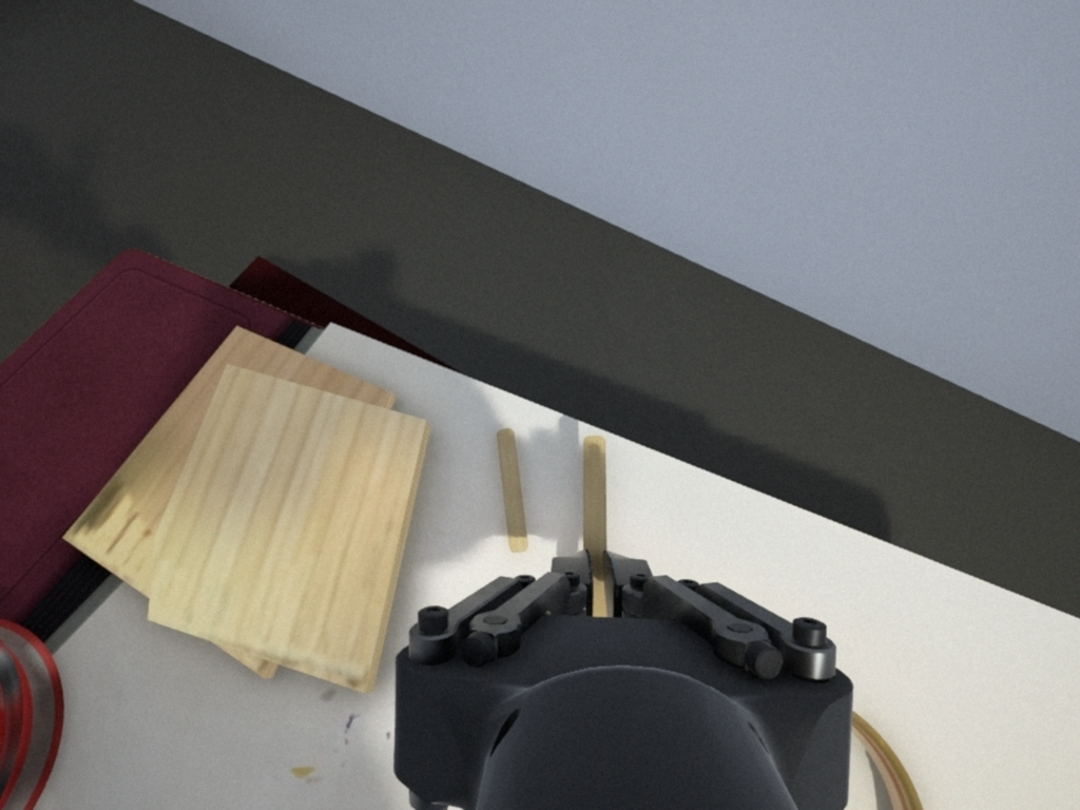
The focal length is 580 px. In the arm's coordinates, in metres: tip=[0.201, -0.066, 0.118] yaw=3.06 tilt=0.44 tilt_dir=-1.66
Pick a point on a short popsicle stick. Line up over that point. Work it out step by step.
Short popsicle stick: pixel (506, 458)
Going straight down, the gripper lands at: (591, 565)
Offset right in the image ≈ -0.041 m
Offset up in the image ≈ 0.049 m
Image right, in the arm's axes = (cos(yaw), sin(yaw)) = (cos(3.06), sin(3.06)) = (-0.997, 0.082)
Image up, in the arm's axes = (-sin(yaw), cos(yaw)) = (-0.082, -0.997)
Move = offset right · image right + offset up · image up = -0.041 · (-0.997, 0.082) + 0.049 · (-0.082, -0.997) = (0.037, -0.052) m
Goal = tip + move = (0.201, -0.066) + (0.037, -0.052) = (0.238, -0.118) m
Length of the move = √(0.037² + (-0.052)²) = 0.064 m
Lined up before moving (within 0.02 m)? 0.064 ≥ 0.02, so no
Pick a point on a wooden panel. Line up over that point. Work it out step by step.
Wooden panel: pixel (295, 558)
Going straight down, the gripper lands at: (591, 565)
Offset right in the image ≈ -0.127 m
Offset up in the image ≈ -0.003 m
Image right, in the arm's axes = (cos(yaw), sin(yaw)) = (cos(3.06), sin(3.06)) = (-0.997, 0.082)
Image up, in the arm's axes = (-sin(yaw), cos(yaw)) = (-0.082, -0.997)
Move = offset right · image right + offset up · image up = -0.127 · (-0.997, 0.082) + (-0.003) · (-0.082, -0.997) = (0.127, -0.007) m
Goal = tip + move = (0.201, -0.066) + (0.127, -0.007) = (0.328, -0.073) m
Length of the move = √(0.127² + (-0.007)²) = 0.127 m
Lined up before moving (within 0.02 m)? 0.127 ≥ 0.02, so no
